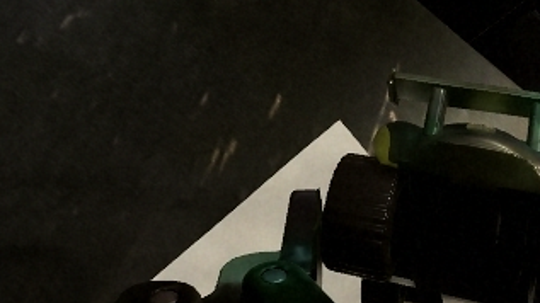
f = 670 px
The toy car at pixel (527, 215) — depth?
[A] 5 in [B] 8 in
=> [A] 5 in
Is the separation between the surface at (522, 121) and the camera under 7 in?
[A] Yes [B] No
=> [B] No
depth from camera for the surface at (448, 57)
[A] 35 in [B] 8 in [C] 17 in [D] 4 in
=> [C] 17 in
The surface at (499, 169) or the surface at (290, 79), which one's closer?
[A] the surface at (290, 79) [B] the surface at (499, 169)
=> [B] the surface at (499, 169)
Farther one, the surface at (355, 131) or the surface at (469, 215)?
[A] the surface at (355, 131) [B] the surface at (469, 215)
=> [A] the surface at (355, 131)
